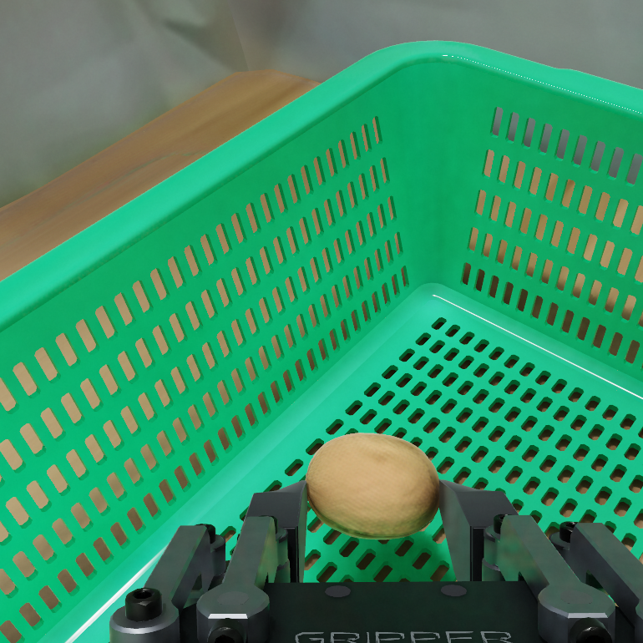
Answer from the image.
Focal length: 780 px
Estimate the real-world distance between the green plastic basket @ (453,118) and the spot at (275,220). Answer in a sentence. The green plastic basket @ (453,118) and the spot at (275,220) are 9.1 cm apart.
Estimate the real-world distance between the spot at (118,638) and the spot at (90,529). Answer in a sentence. The spot at (118,638) and the spot at (90,529) are 13.8 cm apart.
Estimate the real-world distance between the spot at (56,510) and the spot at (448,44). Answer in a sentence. The spot at (56,510) and the spot at (448,44) are 21.8 cm apart.
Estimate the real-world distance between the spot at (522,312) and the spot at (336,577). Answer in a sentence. The spot at (522,312) and the spot at (336,577) are 13.6 cm apart.
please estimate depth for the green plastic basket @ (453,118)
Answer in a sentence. The scene depth at the green plastic basket @ (453,118) is 30.3 cm.
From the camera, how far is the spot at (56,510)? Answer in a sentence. The range from the camera to the spot at (56,510) is 23.0 cm.
